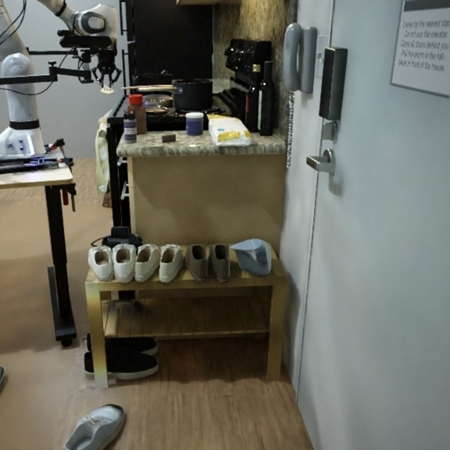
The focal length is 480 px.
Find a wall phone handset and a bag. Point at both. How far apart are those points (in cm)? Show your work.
Wall phone handset: at (296, 80), depth: about 148.9 cm
Bag: at (251, 256), depth: about 163.2 cm
Gap across the image: about 56.5 cm
Depth gap = 163.2 - 148.9 = 14.3 cm
Straight-line distance = sqrt(gap across the image^2 + depth gap^2) = sqrt(56.5^2 + 14.3^2) = 58.3 cm
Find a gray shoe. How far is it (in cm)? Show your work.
Location: (105, 426)
Edge pixels: (82, 417), (108, 443)
Span in the image = sqrt((108 - 82)^2 + (443 - 417)^2) = 37 px
Actual span: about 12.0 cm
Distance from the camera = focal length * actual span / span in the image = 480 * 12.0 / 37 = 155.7 cm
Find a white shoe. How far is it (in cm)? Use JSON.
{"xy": [100, 268], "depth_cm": 162.6}
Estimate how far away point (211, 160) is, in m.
1.797
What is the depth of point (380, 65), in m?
0.978
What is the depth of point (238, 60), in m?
2.236
